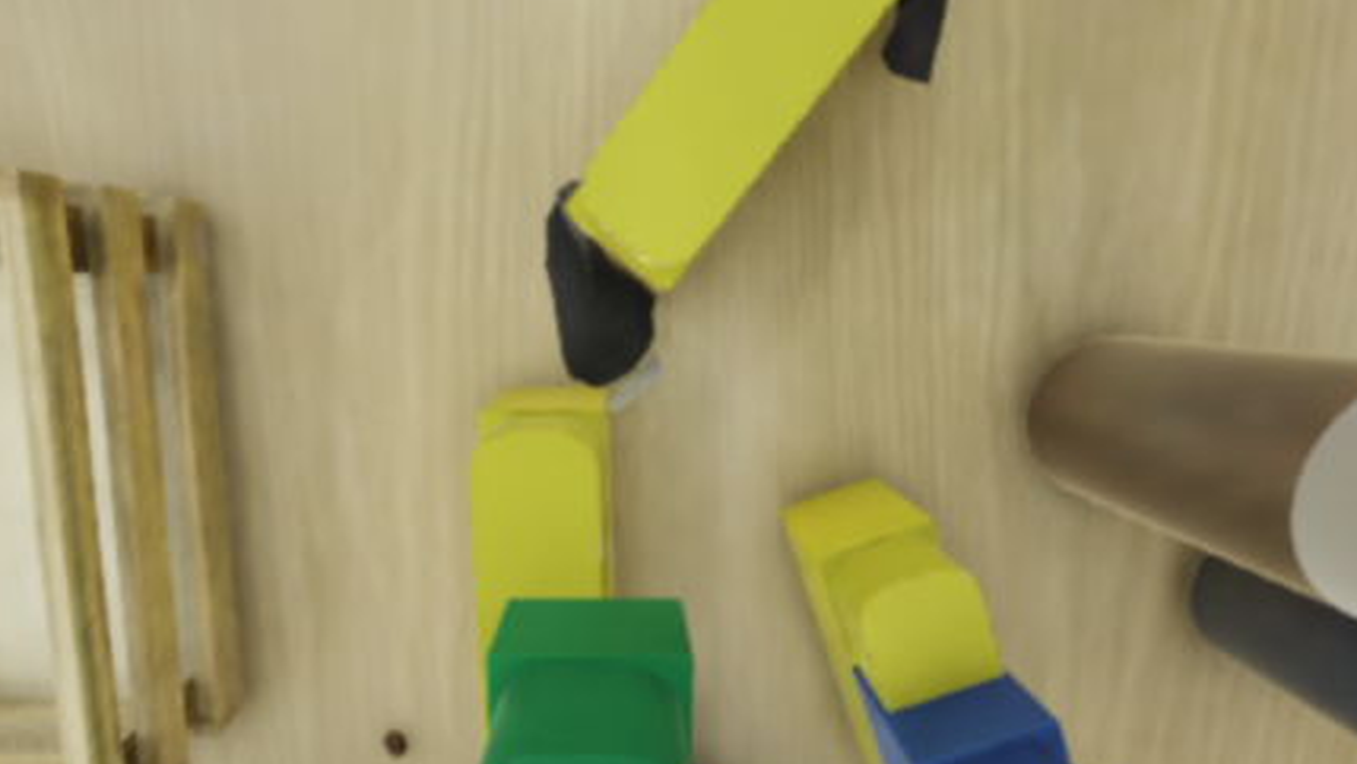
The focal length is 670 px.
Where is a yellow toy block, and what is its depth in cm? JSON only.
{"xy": [730, 52], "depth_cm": 12.9}
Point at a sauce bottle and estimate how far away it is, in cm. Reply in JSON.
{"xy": [1250, 451], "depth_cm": 12.9}
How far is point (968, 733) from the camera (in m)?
0.14
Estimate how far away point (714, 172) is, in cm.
13.3
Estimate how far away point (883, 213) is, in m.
0.19
